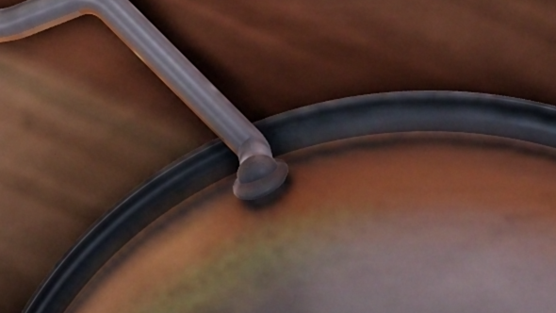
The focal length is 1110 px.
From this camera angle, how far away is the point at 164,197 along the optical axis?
111 millimetres

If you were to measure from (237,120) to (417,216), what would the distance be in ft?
0.075

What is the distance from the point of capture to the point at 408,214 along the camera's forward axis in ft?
0.304

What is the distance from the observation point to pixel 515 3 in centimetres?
10.7

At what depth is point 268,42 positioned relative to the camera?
0.362ft

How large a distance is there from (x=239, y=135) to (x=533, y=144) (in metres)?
0.028

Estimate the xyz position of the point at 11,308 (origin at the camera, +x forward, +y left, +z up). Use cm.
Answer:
(11.8, 2.8, -1.6)

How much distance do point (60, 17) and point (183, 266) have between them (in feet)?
0.093

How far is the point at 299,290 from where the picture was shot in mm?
90

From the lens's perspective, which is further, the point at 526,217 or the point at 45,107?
the point at 45,107

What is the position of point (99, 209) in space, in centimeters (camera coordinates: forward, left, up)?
(11.5, 1.8, -0.5)

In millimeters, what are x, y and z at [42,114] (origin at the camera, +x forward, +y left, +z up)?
(114, 24, 4)

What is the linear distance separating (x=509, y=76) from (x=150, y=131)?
3.6 centimetres

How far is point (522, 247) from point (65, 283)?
0.048 m

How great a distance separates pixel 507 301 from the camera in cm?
8.6

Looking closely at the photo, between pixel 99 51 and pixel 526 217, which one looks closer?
pixel 526 217

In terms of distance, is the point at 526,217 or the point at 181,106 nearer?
the point at 526,217

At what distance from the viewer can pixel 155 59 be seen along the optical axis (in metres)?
0.107

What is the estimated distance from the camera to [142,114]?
0.113 metres

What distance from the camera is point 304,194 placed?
98mm
